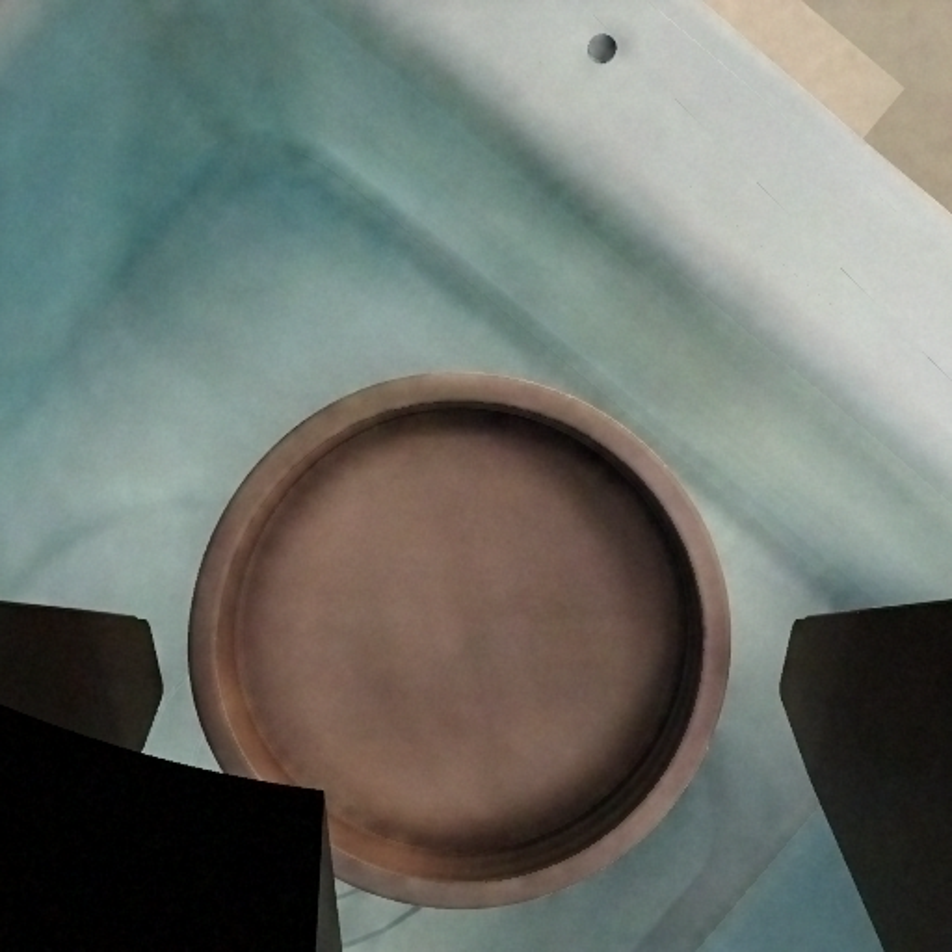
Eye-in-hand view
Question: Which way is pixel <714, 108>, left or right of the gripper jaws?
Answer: right

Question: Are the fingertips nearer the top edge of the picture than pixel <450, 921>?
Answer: yes

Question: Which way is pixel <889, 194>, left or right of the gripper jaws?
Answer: right

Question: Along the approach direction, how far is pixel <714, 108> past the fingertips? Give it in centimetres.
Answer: 3.7 cm

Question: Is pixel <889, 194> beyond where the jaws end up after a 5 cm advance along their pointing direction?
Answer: no

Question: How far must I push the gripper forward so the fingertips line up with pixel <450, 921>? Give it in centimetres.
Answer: 2.1 cm

